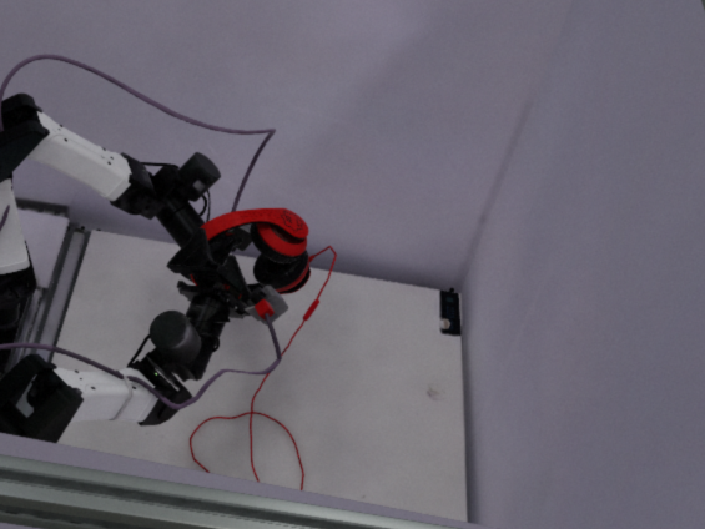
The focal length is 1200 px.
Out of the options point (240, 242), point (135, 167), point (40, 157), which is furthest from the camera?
point (240, 242)

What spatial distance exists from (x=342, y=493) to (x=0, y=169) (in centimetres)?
73.0

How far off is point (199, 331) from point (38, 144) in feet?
1.181

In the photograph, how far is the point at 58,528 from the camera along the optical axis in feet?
2.408

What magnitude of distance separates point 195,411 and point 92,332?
23.6 centimetres

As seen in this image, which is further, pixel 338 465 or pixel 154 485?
pixel 338 465

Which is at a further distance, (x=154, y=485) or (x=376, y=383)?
(x=376, y=383)

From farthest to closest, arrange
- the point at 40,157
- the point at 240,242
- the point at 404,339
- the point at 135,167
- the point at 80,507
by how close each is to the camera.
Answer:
1. the point at 404,339
2. the point at 240,242
3. the point at 135,167
4. the point at 40,157
5. the point at 80,507

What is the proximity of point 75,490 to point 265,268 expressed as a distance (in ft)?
3.802

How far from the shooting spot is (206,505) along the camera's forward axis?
746mm

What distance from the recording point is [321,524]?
29.70 inches

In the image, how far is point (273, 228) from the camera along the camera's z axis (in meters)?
1.808

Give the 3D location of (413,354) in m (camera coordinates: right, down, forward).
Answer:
(0.111, 0.164, 2.170)

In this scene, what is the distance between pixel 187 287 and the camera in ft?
5.563

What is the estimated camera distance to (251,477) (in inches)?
74.86

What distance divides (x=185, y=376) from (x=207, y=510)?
935 millimetres

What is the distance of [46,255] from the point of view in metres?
2.155

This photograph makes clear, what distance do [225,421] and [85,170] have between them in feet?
1.558

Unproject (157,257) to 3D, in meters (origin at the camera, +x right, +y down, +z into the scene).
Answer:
(-0.360, -0.013, 2.212)

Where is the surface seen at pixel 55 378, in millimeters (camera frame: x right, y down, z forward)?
(-365, 140, 1468)

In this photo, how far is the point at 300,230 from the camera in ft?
5.966

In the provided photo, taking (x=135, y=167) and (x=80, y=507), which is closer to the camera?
(x=80, y=507)

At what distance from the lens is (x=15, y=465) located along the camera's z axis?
72.9cm
